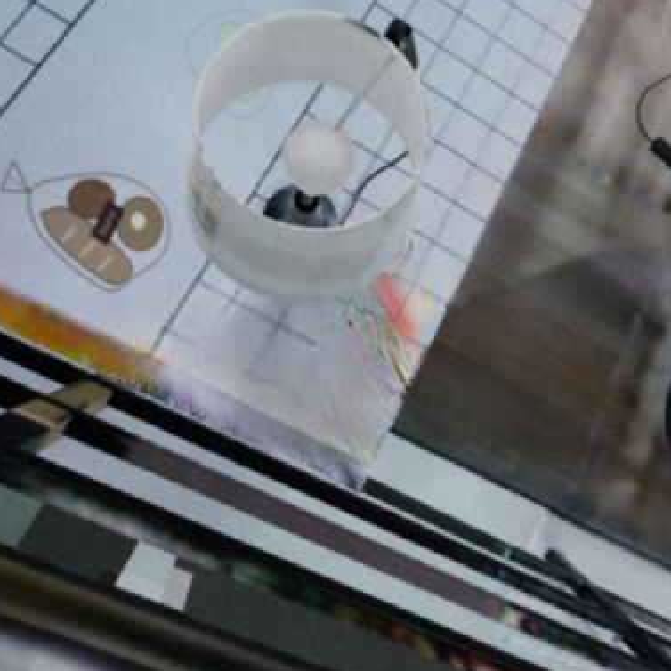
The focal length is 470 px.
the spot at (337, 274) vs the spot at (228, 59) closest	spot at (228, 59)
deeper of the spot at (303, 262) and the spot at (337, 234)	spot at (303, 262)
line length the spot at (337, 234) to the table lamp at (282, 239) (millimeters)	36
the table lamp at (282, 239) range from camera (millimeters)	288
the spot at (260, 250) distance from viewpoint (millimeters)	318
